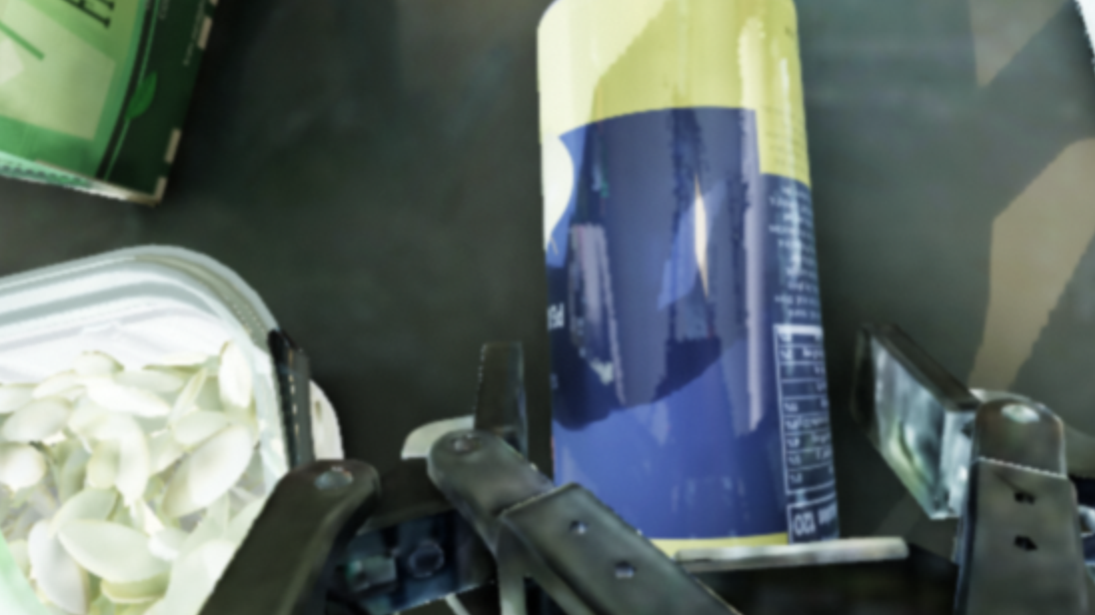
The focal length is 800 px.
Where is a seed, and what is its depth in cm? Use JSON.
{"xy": [68, 594], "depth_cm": 18.4}
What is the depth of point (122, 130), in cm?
21.1
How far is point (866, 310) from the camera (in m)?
0.19
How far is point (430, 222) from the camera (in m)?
0.21
